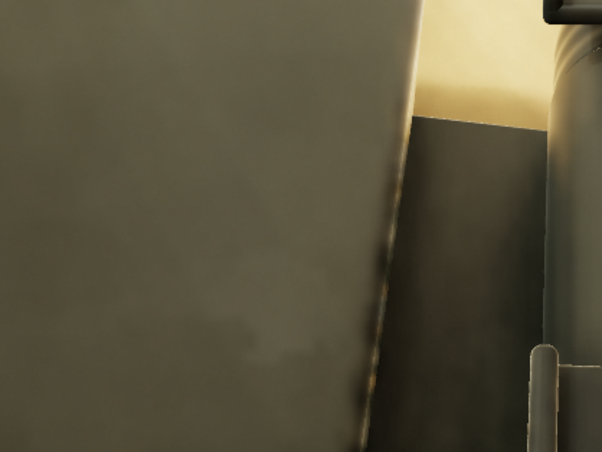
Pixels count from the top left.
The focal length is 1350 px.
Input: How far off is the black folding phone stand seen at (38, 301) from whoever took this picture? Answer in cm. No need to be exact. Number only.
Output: 12
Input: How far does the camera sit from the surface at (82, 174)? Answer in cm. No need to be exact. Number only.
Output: 13
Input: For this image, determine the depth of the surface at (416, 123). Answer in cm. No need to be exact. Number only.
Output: 17
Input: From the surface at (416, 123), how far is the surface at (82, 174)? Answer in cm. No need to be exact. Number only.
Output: 5
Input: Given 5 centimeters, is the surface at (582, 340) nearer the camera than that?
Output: No.
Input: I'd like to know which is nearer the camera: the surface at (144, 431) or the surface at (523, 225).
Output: surface at (144, 431)
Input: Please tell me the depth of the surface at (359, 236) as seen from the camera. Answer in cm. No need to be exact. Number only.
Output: 12
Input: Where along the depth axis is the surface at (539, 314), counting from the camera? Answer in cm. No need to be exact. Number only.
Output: 14
